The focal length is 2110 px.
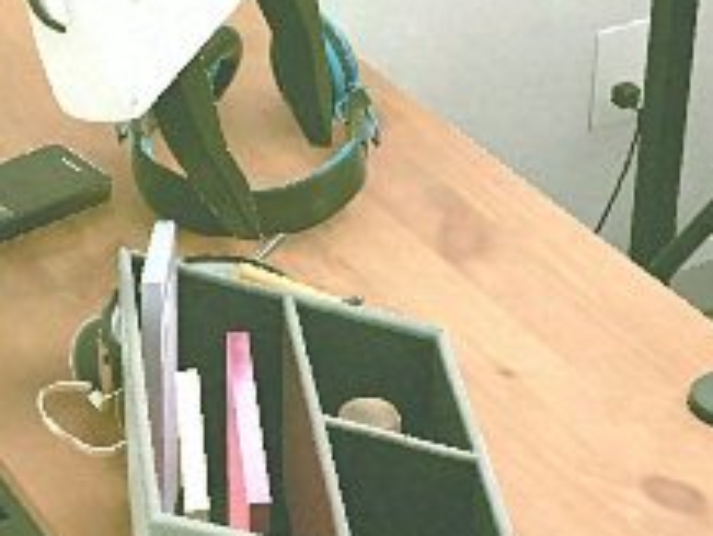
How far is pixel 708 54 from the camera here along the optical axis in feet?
7.361

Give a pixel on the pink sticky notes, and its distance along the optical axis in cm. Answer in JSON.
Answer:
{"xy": [244, 412], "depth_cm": 80.2}

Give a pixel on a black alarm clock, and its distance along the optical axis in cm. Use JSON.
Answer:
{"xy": [96, 353], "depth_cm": 96.3}

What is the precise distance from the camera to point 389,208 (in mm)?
1148

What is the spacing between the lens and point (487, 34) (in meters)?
2.054

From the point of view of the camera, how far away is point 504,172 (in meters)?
1.184

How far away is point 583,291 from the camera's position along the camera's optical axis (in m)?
1.084

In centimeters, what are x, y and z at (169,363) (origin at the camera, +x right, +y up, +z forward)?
(-7.7, -3.9, 86.7)

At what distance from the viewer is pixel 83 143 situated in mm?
1202

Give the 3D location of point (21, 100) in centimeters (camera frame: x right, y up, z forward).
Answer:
(-19.8, 9.9, 124.3)

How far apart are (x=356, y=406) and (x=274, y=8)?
0.694ft

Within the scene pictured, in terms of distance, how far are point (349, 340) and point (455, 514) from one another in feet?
0.313

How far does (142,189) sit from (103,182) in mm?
23

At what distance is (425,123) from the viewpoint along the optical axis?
1.230m

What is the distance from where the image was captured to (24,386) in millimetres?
1004

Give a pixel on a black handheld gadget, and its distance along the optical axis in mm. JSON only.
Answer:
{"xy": [57, 179], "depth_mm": 1139}

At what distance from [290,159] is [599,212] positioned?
1.117 meters
